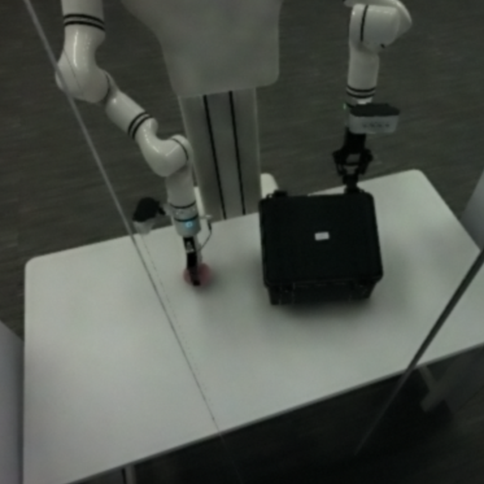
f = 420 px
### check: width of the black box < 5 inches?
No

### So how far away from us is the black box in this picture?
Approximately 38 inches

